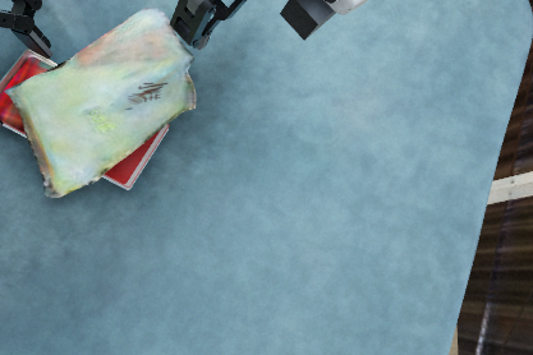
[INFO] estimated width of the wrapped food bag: 10.2 cm.
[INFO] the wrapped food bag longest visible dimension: 16.9 cm.
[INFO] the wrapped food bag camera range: 48.0 cm.
